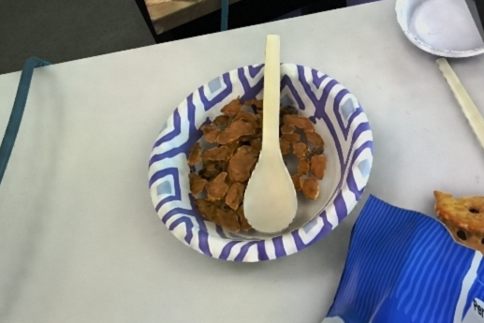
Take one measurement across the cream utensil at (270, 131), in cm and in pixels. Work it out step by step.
True size ≈ 14.6 cm
Endpoints: (270, 34), (270, 233)
Apparent size = 233 − 34 = 199 px
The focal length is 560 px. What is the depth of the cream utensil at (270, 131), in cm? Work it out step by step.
Depth = focal length × true size ÷ apparent size = 560 × 14.6 ÷ 199 = 41.1 cm
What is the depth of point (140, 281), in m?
0.37
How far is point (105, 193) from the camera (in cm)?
41.8
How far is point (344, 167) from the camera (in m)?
0.37
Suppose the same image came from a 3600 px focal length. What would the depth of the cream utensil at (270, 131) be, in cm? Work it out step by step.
Depth = focal length × true size ÷ apparent size = 3600 × 14.6 ÷ 199 = 264.1 cm
